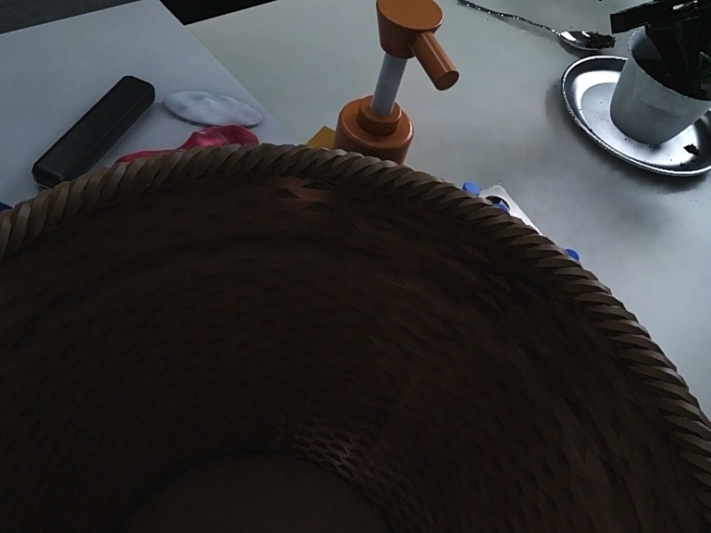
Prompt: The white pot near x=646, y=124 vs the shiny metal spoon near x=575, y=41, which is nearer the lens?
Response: white pot

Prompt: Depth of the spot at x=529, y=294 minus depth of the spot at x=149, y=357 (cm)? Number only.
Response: -4.5

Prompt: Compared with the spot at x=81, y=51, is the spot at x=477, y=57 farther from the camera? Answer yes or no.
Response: Yes.

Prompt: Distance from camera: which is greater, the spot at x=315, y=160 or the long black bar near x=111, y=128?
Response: long black bar near x=111, y=128

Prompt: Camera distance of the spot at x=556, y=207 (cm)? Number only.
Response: 63.8

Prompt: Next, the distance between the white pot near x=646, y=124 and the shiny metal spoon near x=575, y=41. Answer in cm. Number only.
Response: 19.6

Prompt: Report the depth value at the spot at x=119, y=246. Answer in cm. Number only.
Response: 25.0

